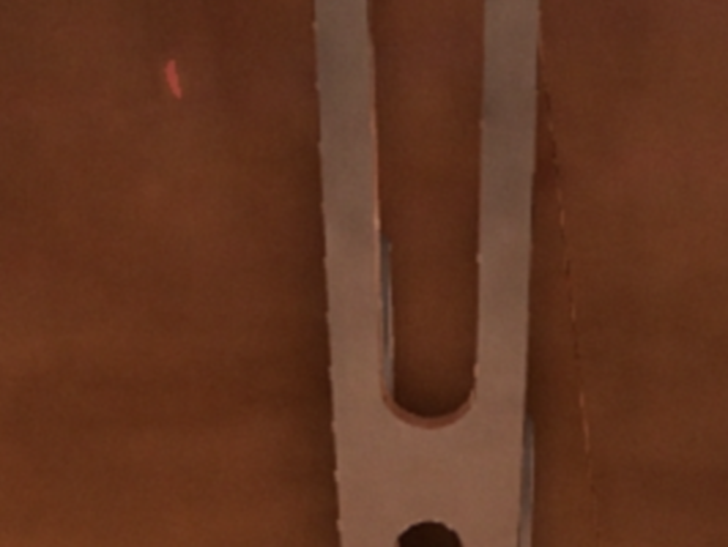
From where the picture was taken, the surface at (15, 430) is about 15.5 centimetres away.
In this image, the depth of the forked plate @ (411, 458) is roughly 14.4 centimetres.
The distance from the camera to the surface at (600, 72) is 12.6 centimetres.
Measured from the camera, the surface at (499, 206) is 13.1 centimetres away.
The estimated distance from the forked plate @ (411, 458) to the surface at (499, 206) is 3.7 centimetres.
